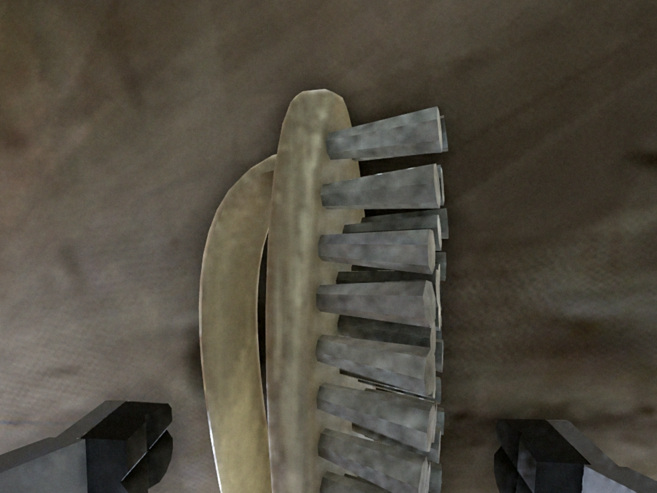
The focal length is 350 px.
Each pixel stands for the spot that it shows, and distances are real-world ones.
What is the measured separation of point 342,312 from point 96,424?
2.46 inches

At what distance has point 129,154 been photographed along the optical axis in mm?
84

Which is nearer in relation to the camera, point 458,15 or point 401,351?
point 401,351

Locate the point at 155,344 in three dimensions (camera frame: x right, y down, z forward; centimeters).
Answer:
(-4.7, 2.6, 9.4)

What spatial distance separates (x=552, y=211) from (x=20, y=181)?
128 millimetres

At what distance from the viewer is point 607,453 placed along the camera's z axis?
93mm

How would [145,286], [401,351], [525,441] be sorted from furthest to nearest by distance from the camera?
[145,286] > [525,441] > [401,351]

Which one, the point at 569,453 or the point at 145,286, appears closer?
the point at 569,453

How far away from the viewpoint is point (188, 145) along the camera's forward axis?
82 mm

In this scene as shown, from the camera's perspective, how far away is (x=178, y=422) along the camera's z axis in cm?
9.9

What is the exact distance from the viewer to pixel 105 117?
82 mm

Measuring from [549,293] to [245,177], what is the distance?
7.6cm

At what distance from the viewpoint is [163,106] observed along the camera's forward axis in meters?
0.081

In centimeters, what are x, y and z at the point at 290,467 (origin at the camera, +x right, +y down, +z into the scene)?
(-0.6, 3.4, 5.3)

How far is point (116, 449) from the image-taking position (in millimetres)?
69

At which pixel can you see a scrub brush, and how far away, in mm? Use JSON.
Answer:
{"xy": [326, 414], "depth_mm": 57}

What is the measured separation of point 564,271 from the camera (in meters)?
0.083

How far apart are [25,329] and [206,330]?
6.4 cm
